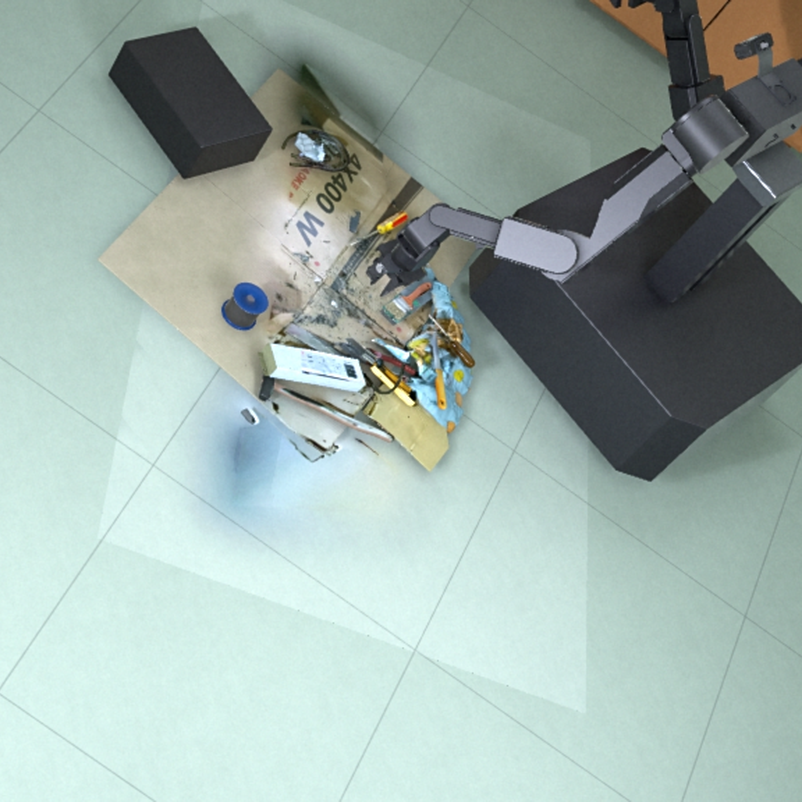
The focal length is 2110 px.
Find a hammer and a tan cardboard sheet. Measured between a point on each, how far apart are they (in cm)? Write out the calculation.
Hammer: at (350, 422), depth ≈ 415.4 cm
Tan cardboard sheet: at (397, 423), depth ≈ 421.8 cm
Difference in the image plane ≈ 9.6 cm
Depth difference = 421.8 - 415.4 = 6.4 cm
Straight-line distance = √(difference in the image plane² + depth difference²) = √(9.6² + 6.4²) = 11.5 cm
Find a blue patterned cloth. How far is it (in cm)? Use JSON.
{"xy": [451, 323], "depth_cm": 442.0}
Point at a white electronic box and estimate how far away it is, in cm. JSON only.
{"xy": [311, 361], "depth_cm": 416.1}
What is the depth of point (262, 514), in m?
3.960
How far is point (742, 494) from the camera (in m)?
4.622
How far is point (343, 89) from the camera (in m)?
4.771
